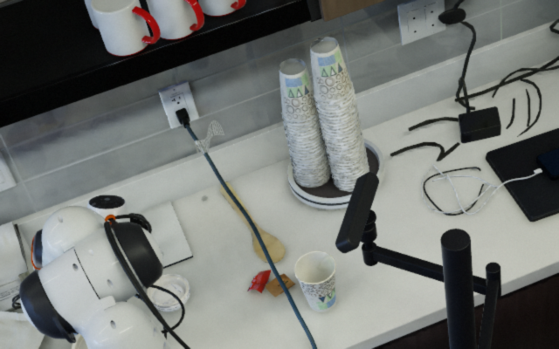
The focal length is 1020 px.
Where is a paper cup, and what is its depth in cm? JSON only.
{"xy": [315, 264], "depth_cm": 216.4}
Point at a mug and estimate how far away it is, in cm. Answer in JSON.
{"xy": [128, 24], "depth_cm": 178.5}
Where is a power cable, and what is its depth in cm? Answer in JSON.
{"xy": [217, 129], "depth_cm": 234.3}
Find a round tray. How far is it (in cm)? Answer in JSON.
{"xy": [319, 197], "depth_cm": 236.5}
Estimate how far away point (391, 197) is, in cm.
237.3
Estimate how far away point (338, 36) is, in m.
2.362
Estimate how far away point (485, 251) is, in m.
2.213
